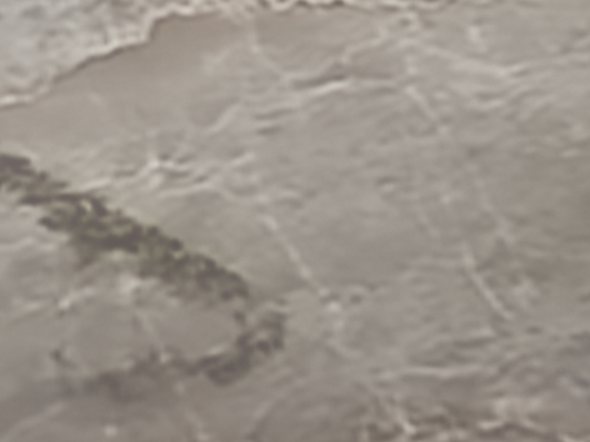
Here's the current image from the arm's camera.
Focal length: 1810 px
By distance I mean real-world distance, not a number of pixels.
Length of the straight line joining the spot at pixel x=51, y=181 and the spot at pixel x=310, y=266? Roughly is fine.
about 3 cm
Distance of the spot at pixel x=15, y=251 from the lens? Roughly is fine.
about 20 cm
Need depth of the spot at pixel x=51, y=181 from the camera. Roughly is fine.
about 21 cm
Estimate the true distance between the spot at pixel x=436, y=219 and the spot at pixel x=290, y=117. Roughly is fine.
about 2 cm
What's the camera depth reading for the spot at pixel x=490, y=351? Roughly is fine.
about 20 cm
